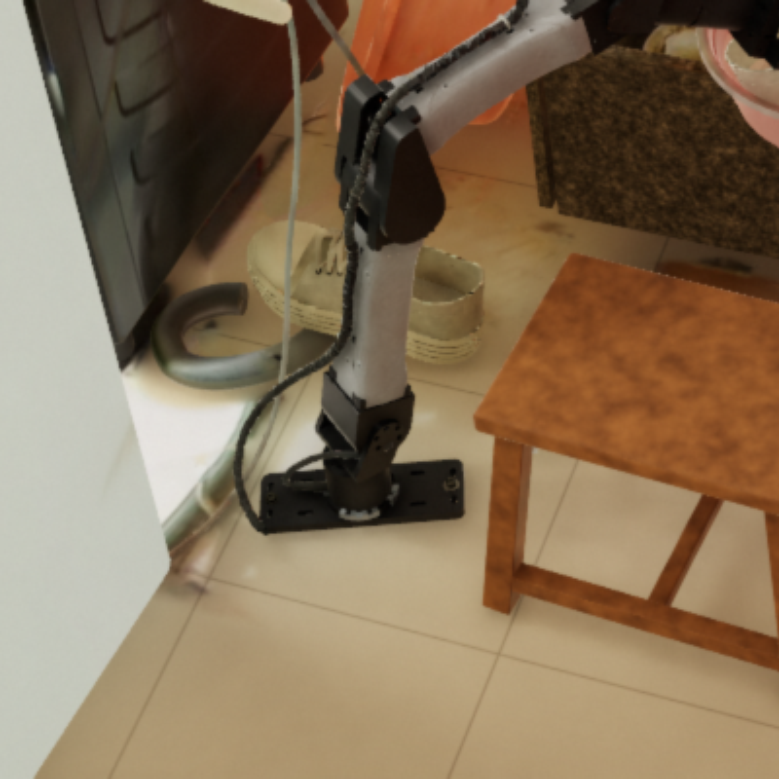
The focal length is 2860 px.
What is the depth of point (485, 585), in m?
2.66
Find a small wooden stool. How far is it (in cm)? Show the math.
Position in the image: (659, 382)
Opposite edges: (638, 629), (740, 294)
Span in pixels = √((740 − 638)² + (629 − 294)²) = 350 px
Actual span ≈ 31.6 cm
Depth = focal length × actual span ÷ span in pixels = 2860 × 31.6 ÷ 350 = 258.2 cm
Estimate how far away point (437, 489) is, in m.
2.78
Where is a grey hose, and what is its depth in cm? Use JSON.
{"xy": [180, 369], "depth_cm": 290.4}
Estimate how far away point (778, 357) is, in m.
2.50
